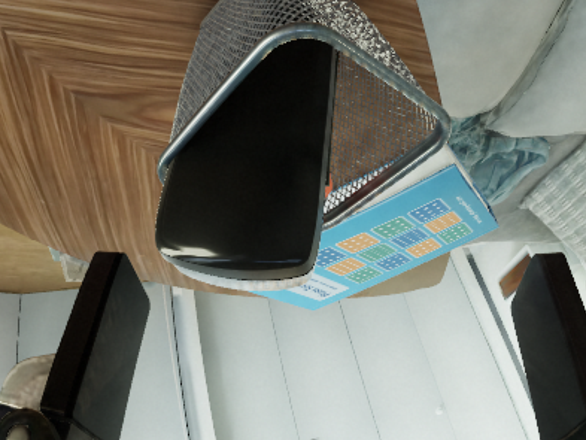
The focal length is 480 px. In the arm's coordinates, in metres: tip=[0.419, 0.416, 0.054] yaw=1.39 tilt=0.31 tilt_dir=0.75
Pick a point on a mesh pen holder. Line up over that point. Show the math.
Mesh pen holder: at (212, 41)
Going straight down, the gripper lands at: (268, 17)
Error right in the picture ≈ -0.024 m
Error up in the picture ≈ -0.032 m
Picture right, in the arm's axes = (cos(yaw), sin(yaw)) = (cos(1.39), sin(1.39)) = (0.180, 0.984)
Picture up, in the arm's axes = (-sin(yaw), cos(yaw)) = (-0.984, 0.180)
Move = error right · picture right + error up · picture up = -0.024 · (0.180, 0.984) + (-0.032) · (-0.984, 0.180) = (0.027, -0.029) m
Target = tip + move = (0.419, 0.416) + (0.027, -0.029) = (0.446, 0.387) m
Length of the move = √(0.027² + (-0.029)²) = 0.040 m
Lined up before moving (within 0.02 m)? 0.040 ≥ 0.02, so no
